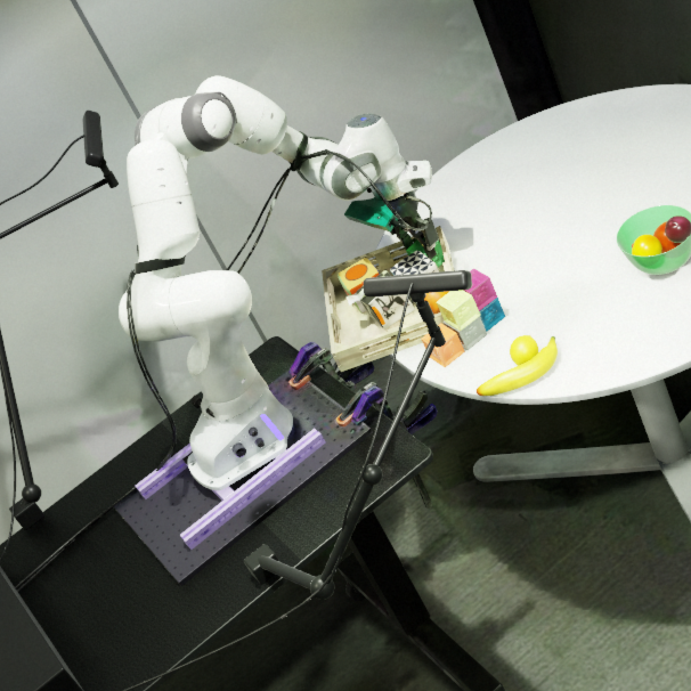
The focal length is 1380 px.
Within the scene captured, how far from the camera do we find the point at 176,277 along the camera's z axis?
2.482m

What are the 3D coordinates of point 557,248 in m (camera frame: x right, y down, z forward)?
(0.440, -0.203, 2.875)

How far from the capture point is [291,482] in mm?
2586

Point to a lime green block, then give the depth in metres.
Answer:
[465, 311], 2.697 metres

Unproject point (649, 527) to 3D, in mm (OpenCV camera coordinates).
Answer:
(702, 420, 3204)

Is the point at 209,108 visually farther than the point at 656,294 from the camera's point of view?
No

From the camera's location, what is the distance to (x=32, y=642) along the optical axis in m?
2.418

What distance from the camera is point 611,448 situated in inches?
133.61

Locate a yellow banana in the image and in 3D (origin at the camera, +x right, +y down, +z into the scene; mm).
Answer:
(498, 383), at (287, 71, 2593)

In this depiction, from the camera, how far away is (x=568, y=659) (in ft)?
9.912

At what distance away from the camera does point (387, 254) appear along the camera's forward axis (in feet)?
9.894

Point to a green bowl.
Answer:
(656, 216)

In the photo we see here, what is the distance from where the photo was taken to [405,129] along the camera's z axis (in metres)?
3.796

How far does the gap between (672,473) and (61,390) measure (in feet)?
4.999

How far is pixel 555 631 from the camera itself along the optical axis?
308.9 centimetres

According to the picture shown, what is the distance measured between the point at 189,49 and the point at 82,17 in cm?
29.0

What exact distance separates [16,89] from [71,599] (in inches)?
48.08

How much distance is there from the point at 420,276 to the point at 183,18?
4.794 ft

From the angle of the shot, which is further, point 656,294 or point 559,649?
point 559,649

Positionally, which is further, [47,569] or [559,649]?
[559,649]
